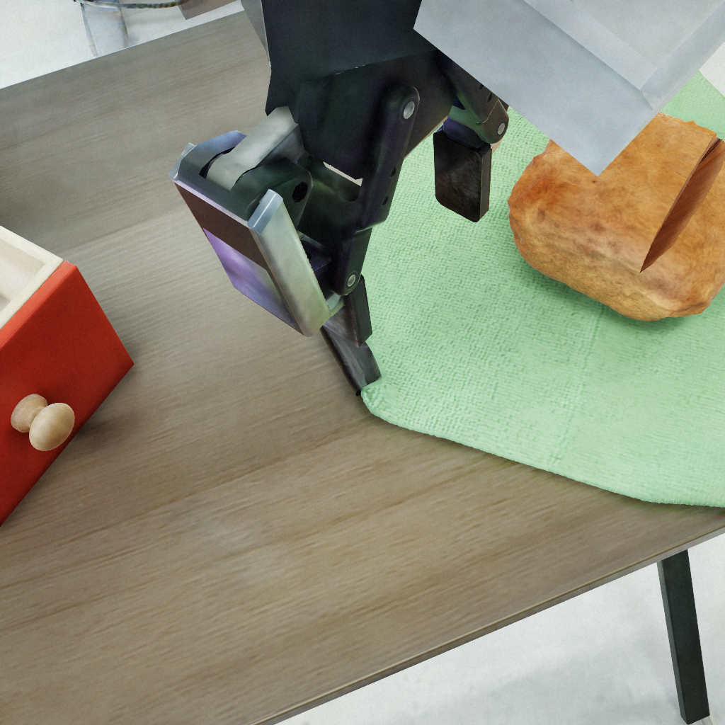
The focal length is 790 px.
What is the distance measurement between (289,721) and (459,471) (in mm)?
741

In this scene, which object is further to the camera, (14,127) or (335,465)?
(14,127)

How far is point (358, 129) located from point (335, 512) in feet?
0.661

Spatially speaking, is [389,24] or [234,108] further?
[234,108]

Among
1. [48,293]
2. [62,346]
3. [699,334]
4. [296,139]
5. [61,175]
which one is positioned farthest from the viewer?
[61,175]

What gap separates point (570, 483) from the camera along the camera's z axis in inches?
14.25

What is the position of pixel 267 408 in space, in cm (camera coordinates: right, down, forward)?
(-4.8, 2.3, 39.7)

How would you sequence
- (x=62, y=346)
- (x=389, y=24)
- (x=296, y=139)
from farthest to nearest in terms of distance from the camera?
1. (x=62, y=346)
2. (x=296, y=139)
3. (x=389, y=24)

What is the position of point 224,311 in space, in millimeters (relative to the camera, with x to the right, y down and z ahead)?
(-75, -28, 430)

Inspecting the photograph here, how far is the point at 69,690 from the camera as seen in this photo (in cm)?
33.7

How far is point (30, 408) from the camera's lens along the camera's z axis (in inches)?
13.71

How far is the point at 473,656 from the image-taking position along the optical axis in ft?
3.274

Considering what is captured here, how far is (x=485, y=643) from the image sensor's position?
100.4 cm

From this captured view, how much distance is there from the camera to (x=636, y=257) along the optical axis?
1.167 feet

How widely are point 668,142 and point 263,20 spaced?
0.823 feet

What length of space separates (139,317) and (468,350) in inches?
7.06

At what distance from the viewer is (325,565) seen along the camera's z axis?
35.3 cm

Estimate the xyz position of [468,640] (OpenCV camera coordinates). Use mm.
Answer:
(46, 120, 341)

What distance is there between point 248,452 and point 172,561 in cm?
6.1

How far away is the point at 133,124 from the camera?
51.2 cm

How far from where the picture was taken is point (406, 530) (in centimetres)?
35.8

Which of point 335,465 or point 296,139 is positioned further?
point 335,465

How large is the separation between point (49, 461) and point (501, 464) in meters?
0.220
